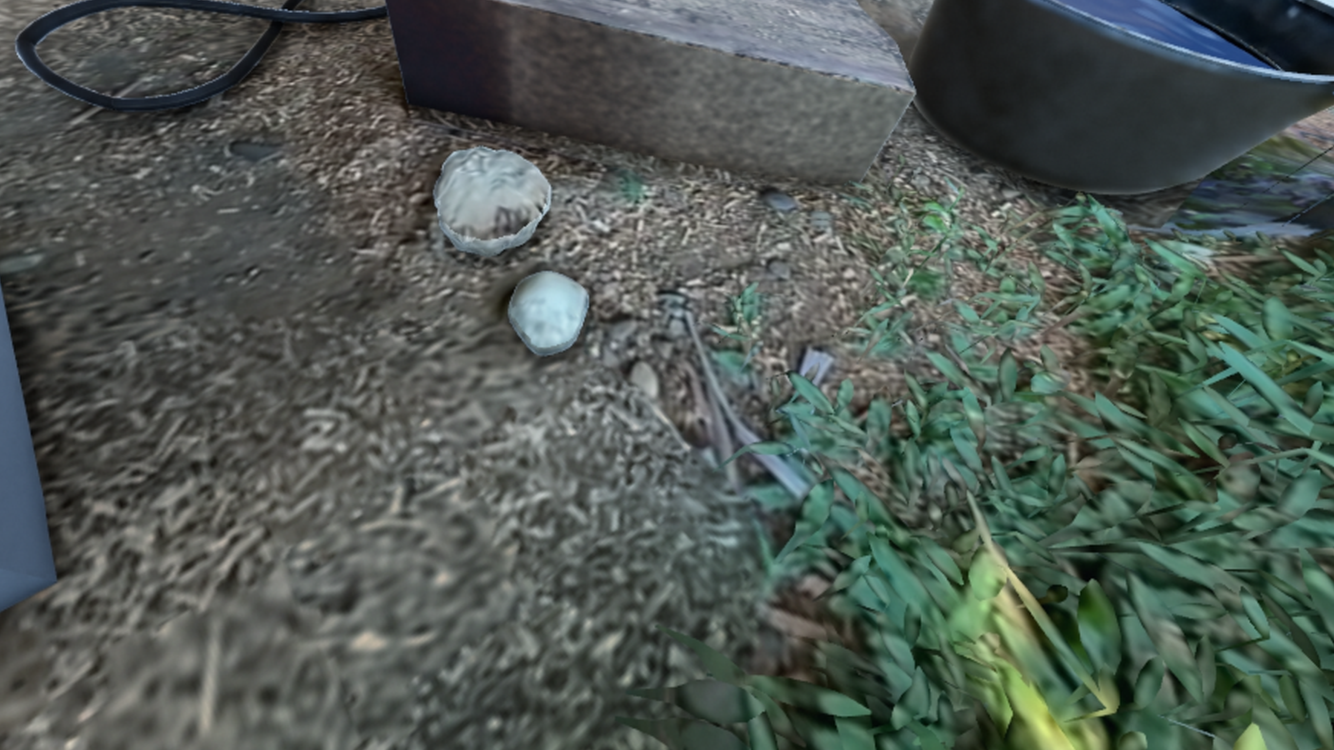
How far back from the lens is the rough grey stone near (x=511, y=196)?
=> The rough grey stone near (x=511, y=196) sits about 0.226 meters away.
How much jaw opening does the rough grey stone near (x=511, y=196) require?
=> Close to 0.051 meters.
